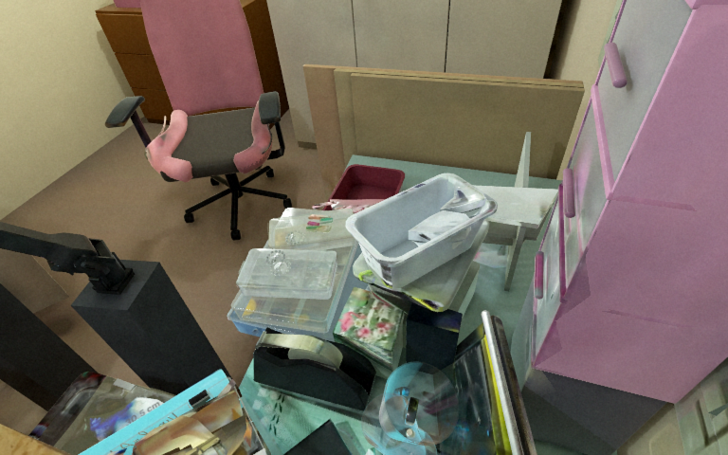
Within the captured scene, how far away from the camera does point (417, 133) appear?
1.13 metres

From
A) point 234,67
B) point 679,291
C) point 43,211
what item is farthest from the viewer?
point 43,211

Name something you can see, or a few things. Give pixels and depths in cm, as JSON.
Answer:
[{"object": "black tape dispenser", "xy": [317, 360], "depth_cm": 64.6}, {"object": "floral box", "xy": [370, 329], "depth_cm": 66.8}, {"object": "clear compartment case", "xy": [317, 313], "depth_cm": 69.1}, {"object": "pink swivel chair", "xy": [217, 33], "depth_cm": 197.1}, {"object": "white basket", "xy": [384, 229], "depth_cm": 64.7}, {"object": "small clear box", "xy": [306, 267], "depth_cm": 72.7}]

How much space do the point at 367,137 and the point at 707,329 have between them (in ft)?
3.15

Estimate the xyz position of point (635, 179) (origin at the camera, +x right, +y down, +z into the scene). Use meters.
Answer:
(0.191, -0.034, 0.284)

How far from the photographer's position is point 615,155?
1.006 feet

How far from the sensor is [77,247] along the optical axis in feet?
2.66

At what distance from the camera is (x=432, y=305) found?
60.0cm

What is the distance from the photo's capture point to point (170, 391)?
1.18 meters

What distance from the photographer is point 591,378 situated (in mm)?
458

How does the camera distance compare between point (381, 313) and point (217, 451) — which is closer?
point (217, 451)

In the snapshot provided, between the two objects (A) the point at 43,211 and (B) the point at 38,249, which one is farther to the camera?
(A) the point at 43,211

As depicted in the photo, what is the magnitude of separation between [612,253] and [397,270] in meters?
0.28

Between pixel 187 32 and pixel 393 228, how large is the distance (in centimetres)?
184.0

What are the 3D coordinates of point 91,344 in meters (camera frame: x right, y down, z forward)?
(-1.134, 0.487, 1.682)

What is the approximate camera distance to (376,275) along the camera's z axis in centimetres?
62.2

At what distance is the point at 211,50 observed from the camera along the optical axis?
2.01 m

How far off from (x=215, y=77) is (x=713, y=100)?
7.222 ft
